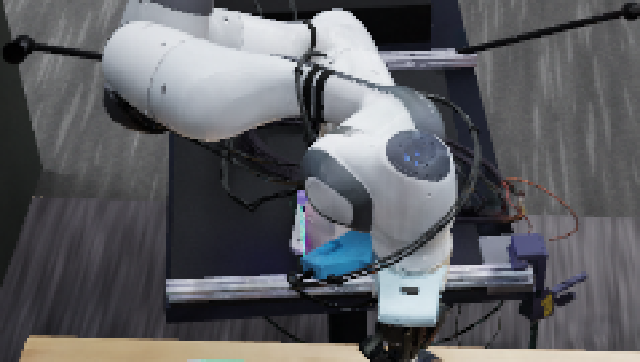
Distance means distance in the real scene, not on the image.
Q1. how far apart the spot at (194, 14) and the spot at (403, 205)
A1. 0.46 m

Q2. Compare the depth of the spot at (129, 320) and the spot at (162, 92). Which is farther?
A2. The spot at (129, 320)

Q3. Quick one: the spot at (73, 304) nearer the lens than the spot at (194, 14)? Write 1 for yes and 0 for no.
A3. 0

Q4. Depth to the spot at (403, 205), please.
A4. 1.39 m

Q5. Could you estimate how far the spot at (290, 63) is from the camera?
A5. 1.59 m

Q6. What's the depth to the spot at (196, 132)?
A6. 1.58 m

Q7. Find the real distance, not the image one, between the spot at (129, 320) and the spot at (290, 63).
A7. 1.91 m

Q8. So how far is the spot at (73, 304) from the spot at (162, 92)?
A8. 1.95 m

